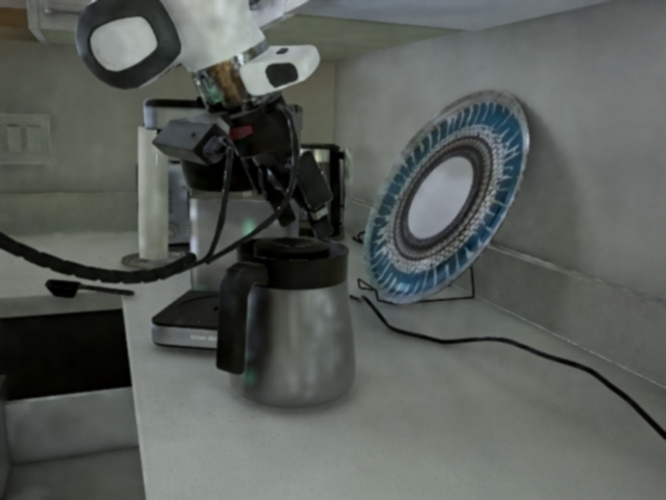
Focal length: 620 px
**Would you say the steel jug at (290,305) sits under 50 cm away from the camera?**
No

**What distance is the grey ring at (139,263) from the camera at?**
136.7 cm

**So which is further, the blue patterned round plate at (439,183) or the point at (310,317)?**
The blue patterned round plate at (439,183)

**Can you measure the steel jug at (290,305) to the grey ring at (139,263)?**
78.4 cm

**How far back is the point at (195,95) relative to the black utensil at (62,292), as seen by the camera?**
66.5 cm

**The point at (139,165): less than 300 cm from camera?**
Yes

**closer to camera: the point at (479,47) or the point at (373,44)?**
The point at (479,47)

